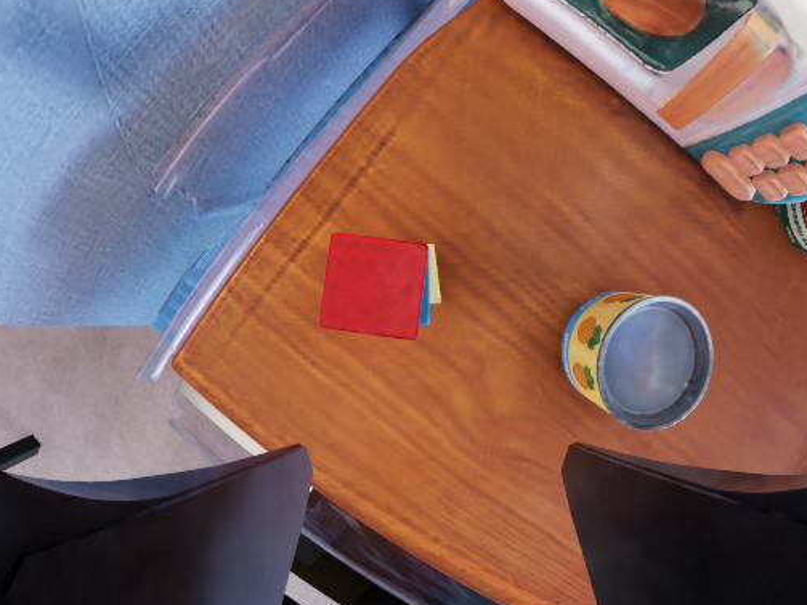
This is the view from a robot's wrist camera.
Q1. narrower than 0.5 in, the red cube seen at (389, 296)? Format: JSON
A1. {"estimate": false}

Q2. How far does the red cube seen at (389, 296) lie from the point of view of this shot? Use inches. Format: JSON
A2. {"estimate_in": 5.7}

